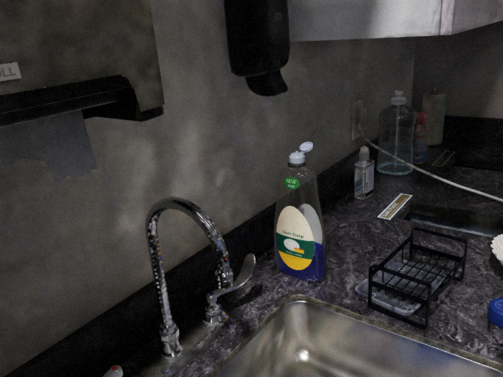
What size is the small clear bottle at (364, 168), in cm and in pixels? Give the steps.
Actual size: about 15.5 cm
Opposite edges: (364, 145), (364, 199)
Apparent size = 199 - 145 = 54 px
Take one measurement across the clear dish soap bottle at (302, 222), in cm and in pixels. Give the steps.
Actual size: about 10.1 cm
Opposite edges: (274, 222), (323, 222)
Apparent size = 323 - 274 = 49 px
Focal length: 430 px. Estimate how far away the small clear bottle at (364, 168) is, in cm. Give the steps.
Distance = focal length * actual size / apparent size = 430 * 15.5 / 54 = 123.4 cm
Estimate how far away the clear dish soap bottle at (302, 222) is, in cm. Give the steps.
Distance = focal length * actual size / apparent size = 430 * 10.1 / 49 = 88.6 cm
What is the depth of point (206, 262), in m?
0.831
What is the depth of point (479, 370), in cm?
66.6
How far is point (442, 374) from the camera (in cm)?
70.8
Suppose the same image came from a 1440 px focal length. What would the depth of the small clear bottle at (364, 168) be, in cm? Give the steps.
Distance = focal length * actual size / apparent size = 1440 * 15.5 / 54 = 413.3 cm
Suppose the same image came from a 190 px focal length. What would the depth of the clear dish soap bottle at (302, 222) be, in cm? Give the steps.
Distance = focal length * actual size / apparent size = 190 * 10.1 / 49 = 39.2 cm
